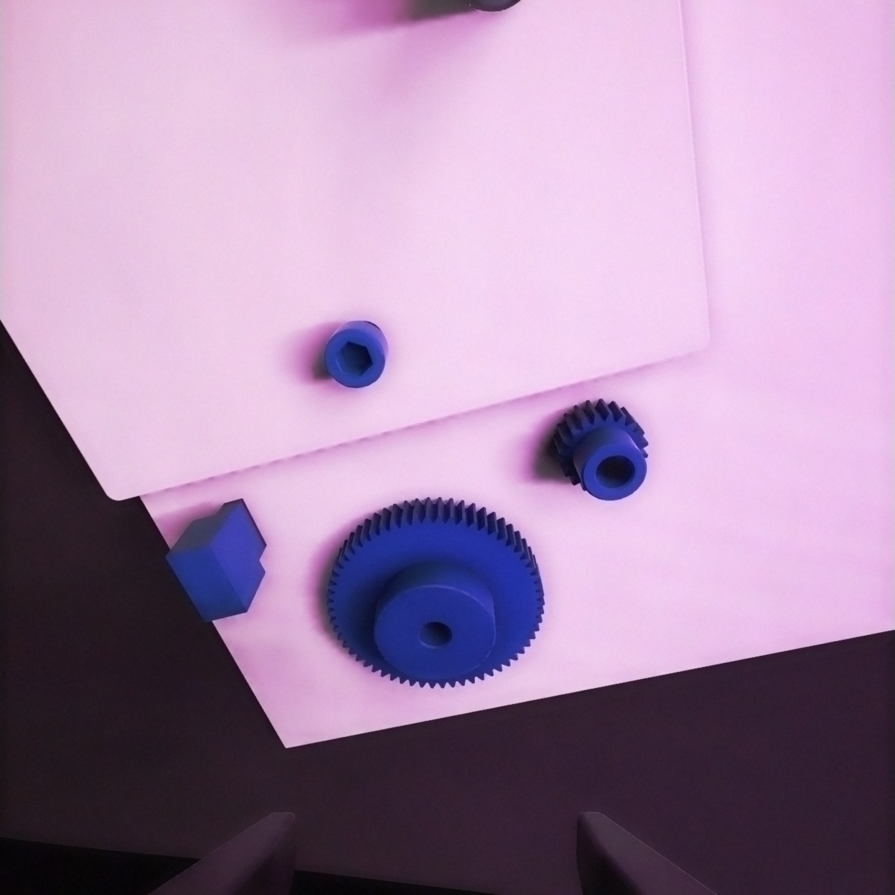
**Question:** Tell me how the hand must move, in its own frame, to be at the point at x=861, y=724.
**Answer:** right: 15.1 centimeters, down: 4.3 centimeters, forward: 10.1 centimeters

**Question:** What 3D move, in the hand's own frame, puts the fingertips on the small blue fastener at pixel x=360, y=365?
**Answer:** left: 1.6 centimeters, up: 8.3 centimeters, forward: 2.7 centimeters

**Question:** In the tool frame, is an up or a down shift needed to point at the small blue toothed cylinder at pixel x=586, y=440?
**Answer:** up

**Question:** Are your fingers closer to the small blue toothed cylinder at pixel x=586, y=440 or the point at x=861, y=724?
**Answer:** the small blue toothed cylinder at pixel x=586, y=440

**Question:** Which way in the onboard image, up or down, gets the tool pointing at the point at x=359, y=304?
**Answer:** up

